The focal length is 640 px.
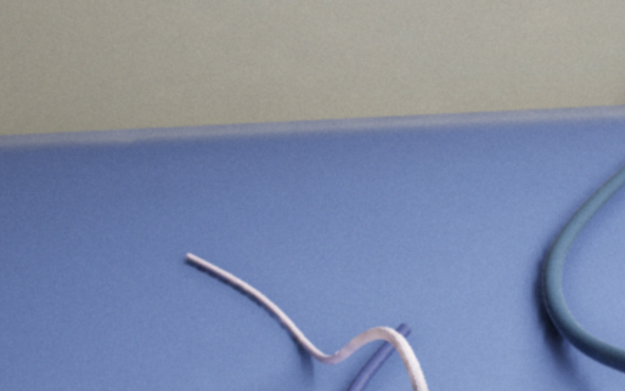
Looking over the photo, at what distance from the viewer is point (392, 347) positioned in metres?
0.228

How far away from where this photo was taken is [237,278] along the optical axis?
268 millimetres

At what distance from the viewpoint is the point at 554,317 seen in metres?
0.233

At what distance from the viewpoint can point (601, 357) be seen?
0.205m

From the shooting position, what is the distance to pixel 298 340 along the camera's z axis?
23.6 cm
